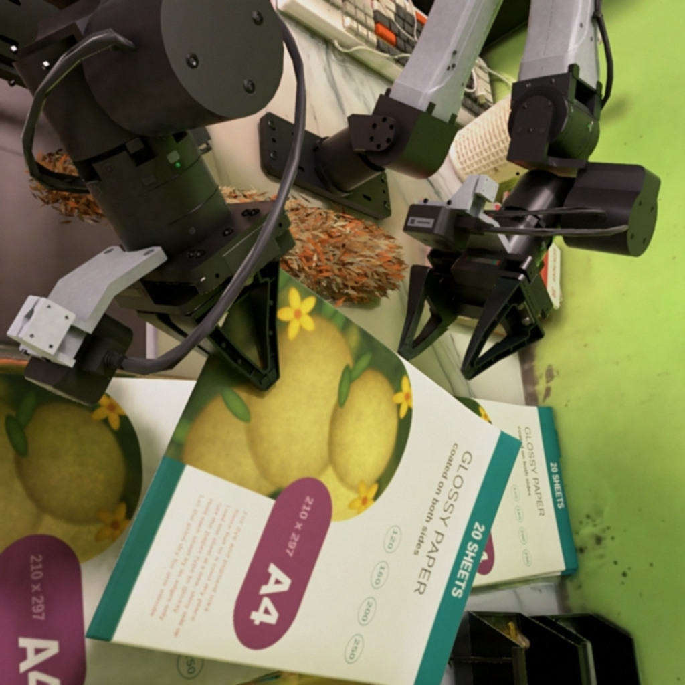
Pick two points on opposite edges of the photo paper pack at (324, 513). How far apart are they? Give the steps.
Actual span ≈ 21.8 cm
Opposite edges: (259, 667), (394, 352)
Span in pixels = √((394 − 259)² + (667 − 352)²) = 343 px
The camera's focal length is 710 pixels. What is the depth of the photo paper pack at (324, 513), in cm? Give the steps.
Depth = focal length × actual span / span in pixels = 710 × 21.8 / 343 = 45.1 cm
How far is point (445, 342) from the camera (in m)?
0.923
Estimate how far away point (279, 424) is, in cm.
42.8
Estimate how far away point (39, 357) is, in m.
0.340
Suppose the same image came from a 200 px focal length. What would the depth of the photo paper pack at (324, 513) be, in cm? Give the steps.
Depth = focal length × actual span / span in pixels = 200 × 21.8 / 343 = 12.7 cm
